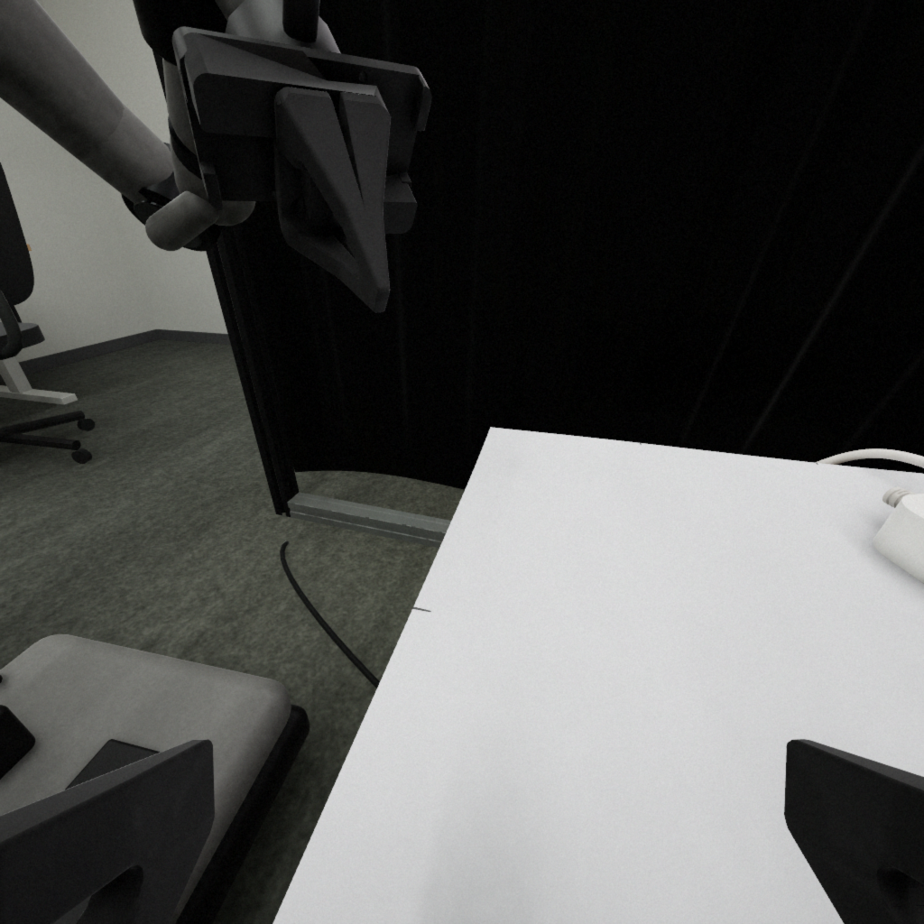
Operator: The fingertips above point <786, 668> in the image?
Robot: no
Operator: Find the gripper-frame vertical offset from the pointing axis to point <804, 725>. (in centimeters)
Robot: down 4.9 centimeters
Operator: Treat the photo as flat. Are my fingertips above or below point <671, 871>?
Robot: above
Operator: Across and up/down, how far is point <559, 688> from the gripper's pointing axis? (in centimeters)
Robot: right 3.2 centimeters / down 4.3 centimeters
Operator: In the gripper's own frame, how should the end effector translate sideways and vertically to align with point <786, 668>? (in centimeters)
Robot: right 12.7 centimeters / down 3.9 centimeters
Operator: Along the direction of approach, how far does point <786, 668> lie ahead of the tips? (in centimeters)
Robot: 10.4 centimeters
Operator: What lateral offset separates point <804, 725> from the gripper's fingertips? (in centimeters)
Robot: right 11.8 centimeters
